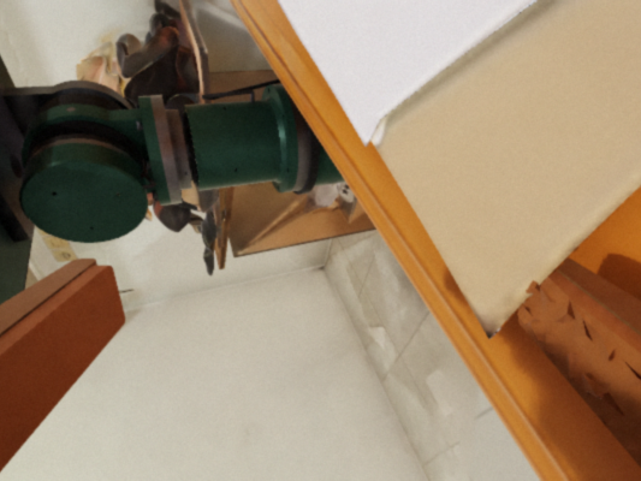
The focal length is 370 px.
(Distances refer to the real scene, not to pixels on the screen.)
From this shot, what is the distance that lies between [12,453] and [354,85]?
112mm

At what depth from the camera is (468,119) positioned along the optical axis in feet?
0.24

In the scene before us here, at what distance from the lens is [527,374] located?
10.5cm

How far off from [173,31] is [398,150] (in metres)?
1.08

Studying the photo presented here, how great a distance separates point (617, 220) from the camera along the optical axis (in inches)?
3.00

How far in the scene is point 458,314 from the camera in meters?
0.13

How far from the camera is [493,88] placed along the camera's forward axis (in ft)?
0.22

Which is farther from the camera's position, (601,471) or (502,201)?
(601,471)

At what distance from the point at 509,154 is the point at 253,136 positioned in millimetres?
385

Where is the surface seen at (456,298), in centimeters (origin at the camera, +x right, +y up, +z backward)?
(4.6, -2.0, -12.7)

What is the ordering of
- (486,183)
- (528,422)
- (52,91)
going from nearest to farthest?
1. (486,183)
2. (528,422)
3. (52,91)

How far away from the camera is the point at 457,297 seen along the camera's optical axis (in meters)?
0.13

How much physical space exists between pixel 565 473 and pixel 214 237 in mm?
1249

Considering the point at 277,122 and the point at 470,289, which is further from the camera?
the point at 277,122

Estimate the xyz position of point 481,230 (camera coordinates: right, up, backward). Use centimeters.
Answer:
(3.1, 0.2, -7.2)

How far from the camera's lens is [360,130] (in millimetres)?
114

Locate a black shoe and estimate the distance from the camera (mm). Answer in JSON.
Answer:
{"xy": [171, 79], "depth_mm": 972}

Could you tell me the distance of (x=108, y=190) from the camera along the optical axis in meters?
0.35
